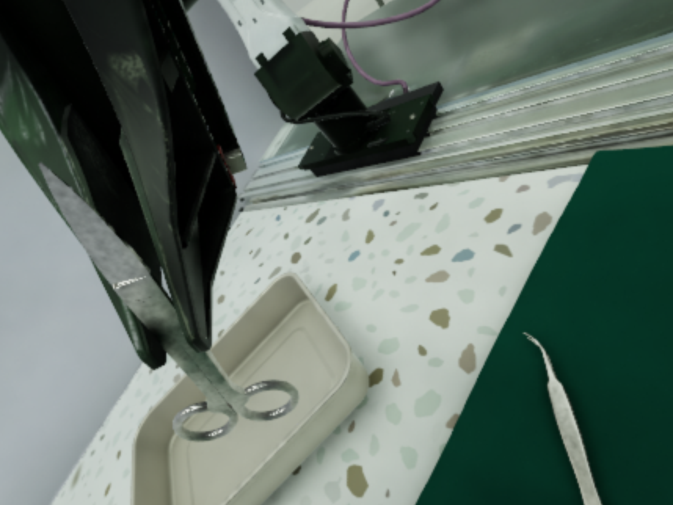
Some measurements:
**Tell me the distance from the camera to the silver scissors seen at (124, 262). [centimetres] Use a full sentence.**
The silver scissors seen at (124, 262) appear at a camera distance of 10.5 cm.

**Distance of the spot at (331, 490) from the lens in centimetres? Use a full sentence.**
Relative to the camera, the spot at (331, 490) sits at a depth of 28.3 cm.

**From where this photo was taken, how far away is the silver tweezers seen at (582, 472) in centimetres? Use a full sentence.**
The z-distance from the camera to the silver tweezers seen at (582, 472) is 20.3 cm.

**The silver tweezers seen at (582, 472) and the spot at (281, 182): distance in centimetres? Use a full sentence.**
distance from the silver tweezers seen at (582, 472) to the spot at (281, 182) is roughly 55.8 cm

